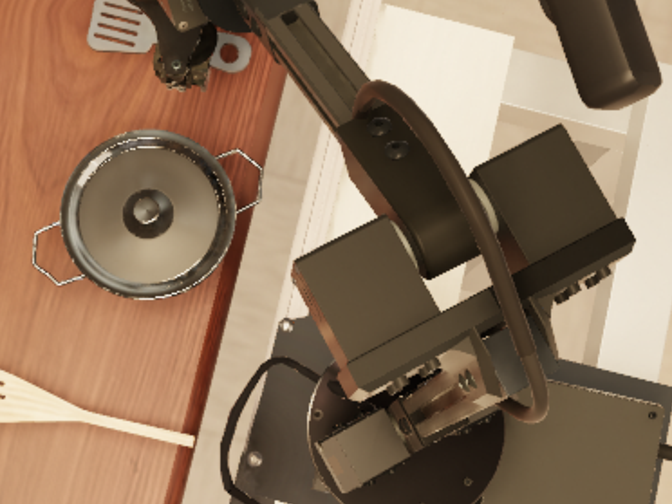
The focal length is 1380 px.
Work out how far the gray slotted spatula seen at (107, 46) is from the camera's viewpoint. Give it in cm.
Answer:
83.5 centimeters
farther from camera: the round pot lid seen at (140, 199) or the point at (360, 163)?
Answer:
The round pot lid seen at (140, 199)
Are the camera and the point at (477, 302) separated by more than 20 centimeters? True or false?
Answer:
True
